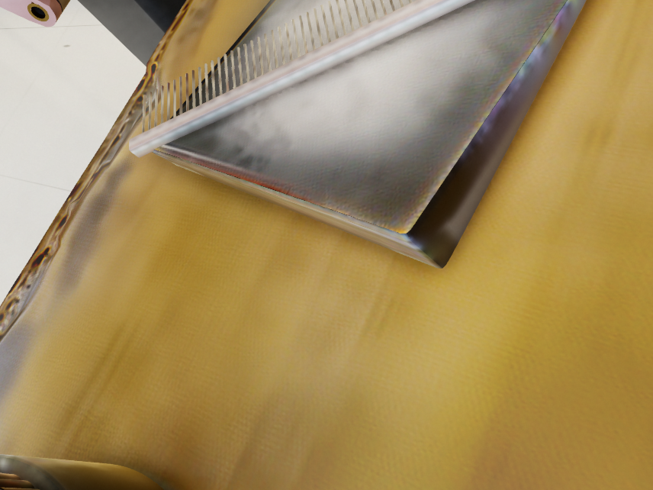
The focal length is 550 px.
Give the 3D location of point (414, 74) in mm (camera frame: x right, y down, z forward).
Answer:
(22, -42, 136)

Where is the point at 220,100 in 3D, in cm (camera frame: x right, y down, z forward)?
(-3.0, -4.2, 15.8)

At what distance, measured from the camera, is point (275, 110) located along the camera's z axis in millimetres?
153

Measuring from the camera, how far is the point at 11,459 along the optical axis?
0.112 metres

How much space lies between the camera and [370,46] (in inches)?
5.74

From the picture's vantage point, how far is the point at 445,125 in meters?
0.123

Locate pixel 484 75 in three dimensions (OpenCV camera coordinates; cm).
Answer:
(3.6, -3.9, 12.6)

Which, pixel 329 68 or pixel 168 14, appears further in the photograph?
pixel 168 14

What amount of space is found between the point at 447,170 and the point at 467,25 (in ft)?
0.151

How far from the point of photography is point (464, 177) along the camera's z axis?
11.9 cm

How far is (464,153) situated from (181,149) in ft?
0.280

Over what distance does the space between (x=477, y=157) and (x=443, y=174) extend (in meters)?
0.010

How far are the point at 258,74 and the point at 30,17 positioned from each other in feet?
0.223

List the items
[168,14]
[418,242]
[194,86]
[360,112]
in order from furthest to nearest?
1. [168,14]
2. [194,86]
3. [360,112]
4. [418,242]

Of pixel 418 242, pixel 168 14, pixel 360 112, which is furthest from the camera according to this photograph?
pixel 168 14

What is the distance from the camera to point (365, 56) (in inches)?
5.84

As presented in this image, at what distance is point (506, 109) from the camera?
12.2cm

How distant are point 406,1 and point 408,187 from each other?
0.066 metres

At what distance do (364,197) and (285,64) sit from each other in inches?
2.10

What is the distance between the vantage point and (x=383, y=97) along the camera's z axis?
0.448 feet

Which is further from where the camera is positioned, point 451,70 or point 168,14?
point 168,14

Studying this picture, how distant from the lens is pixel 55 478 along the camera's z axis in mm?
106

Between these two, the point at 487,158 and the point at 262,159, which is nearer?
the point at 487,158
